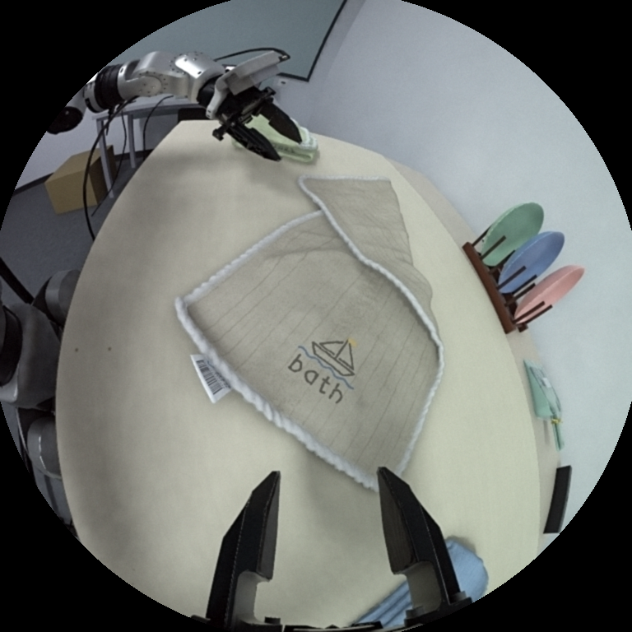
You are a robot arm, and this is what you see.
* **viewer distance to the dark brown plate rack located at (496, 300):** 341 millimetres
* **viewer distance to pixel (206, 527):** 89 millimetres
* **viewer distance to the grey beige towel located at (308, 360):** 169 millimetres
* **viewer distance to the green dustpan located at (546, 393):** 248 millimetres
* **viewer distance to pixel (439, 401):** 197 millimetres
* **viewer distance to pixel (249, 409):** 142 millimetres
